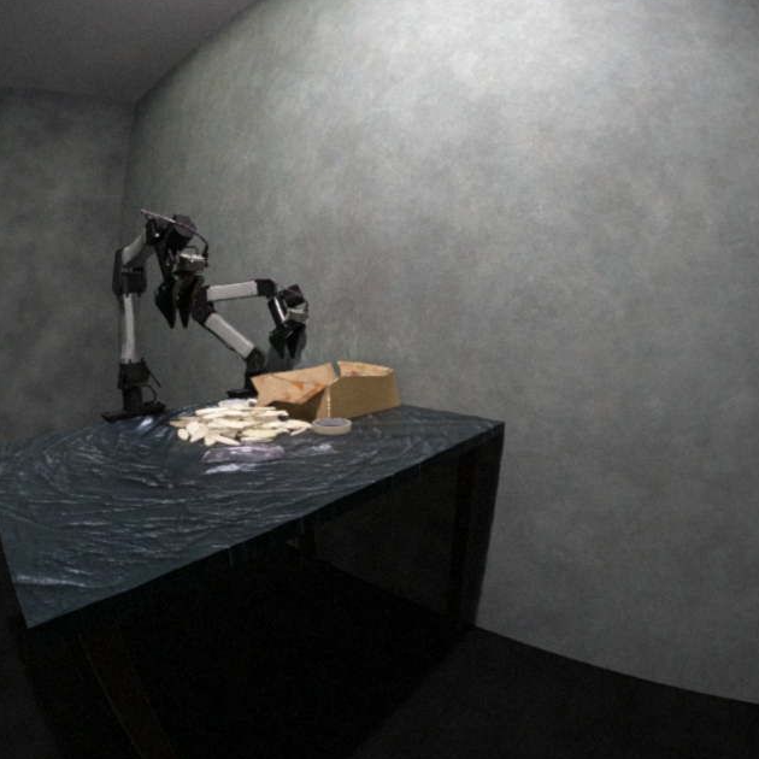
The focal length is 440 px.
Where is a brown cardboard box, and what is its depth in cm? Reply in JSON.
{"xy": [346, 393], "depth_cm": 111.6}
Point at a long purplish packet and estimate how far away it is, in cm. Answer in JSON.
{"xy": [247, 454], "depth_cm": 79.8}
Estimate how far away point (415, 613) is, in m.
1.431
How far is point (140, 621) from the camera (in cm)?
122.5
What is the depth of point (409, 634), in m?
1.322
